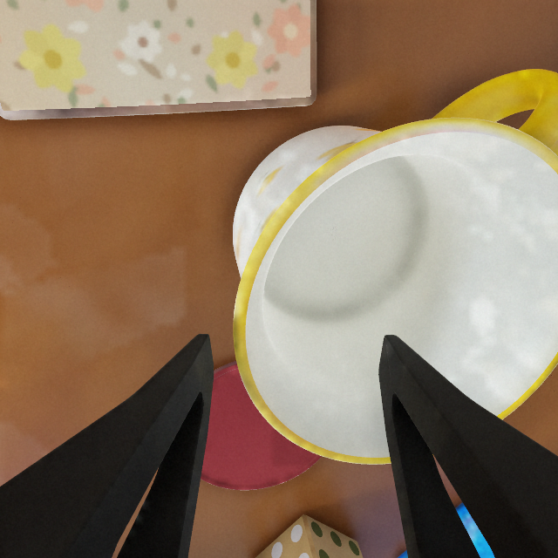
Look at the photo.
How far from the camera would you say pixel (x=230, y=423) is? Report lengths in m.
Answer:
0.222 metres
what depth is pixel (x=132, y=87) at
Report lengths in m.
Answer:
0.138 metres
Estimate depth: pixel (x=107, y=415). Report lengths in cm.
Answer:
7.0 centimetres
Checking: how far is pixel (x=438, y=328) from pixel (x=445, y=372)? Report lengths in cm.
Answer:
2.2 centimetres
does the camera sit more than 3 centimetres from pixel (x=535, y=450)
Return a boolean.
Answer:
true
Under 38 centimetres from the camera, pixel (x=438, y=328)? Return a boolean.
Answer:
true
